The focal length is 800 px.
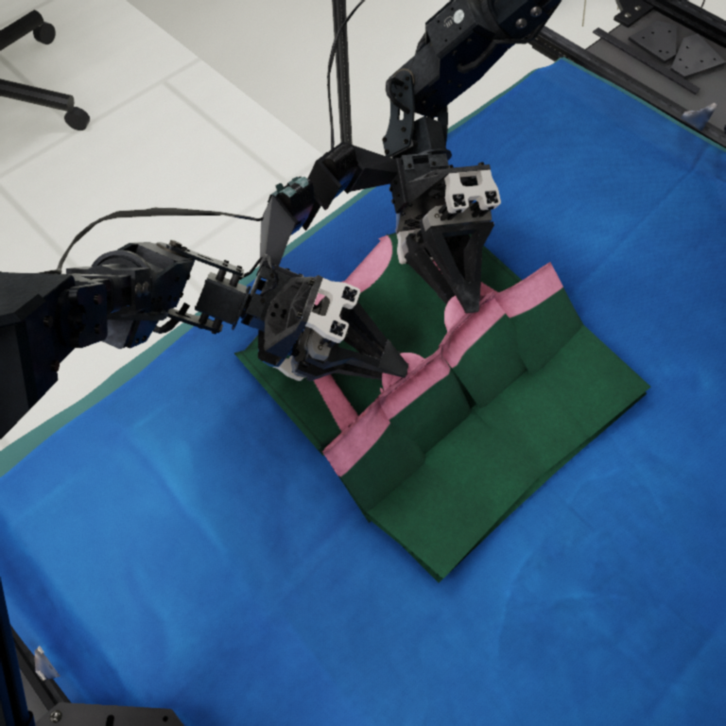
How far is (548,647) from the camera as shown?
0.639 m

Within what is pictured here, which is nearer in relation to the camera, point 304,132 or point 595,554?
point 595,554

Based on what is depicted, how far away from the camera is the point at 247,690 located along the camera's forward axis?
62.7 cm

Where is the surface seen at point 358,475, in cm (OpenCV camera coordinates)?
(-0.4, 9.5, 67.5)

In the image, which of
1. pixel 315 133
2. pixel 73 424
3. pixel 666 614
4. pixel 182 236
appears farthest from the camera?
pixel 315 133

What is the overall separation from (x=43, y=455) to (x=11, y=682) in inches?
15.26

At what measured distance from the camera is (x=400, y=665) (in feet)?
2.081

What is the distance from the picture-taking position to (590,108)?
95.0 centimetres

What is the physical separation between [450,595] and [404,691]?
8.5 cm

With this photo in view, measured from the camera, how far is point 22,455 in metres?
0.736

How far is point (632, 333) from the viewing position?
788 mm

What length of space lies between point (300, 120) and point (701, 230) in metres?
1.339

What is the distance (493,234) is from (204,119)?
53.35 inches

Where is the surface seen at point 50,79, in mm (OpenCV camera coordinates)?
(-818, -741, 2094)

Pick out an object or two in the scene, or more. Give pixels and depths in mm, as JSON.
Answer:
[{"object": "plate", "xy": [692, 49], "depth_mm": 993}, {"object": "flat bar", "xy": [658, 67], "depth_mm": 981}]

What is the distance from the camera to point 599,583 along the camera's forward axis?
664mm

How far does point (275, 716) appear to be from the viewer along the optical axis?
61.8 cm

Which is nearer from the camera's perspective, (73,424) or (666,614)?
(666,614)
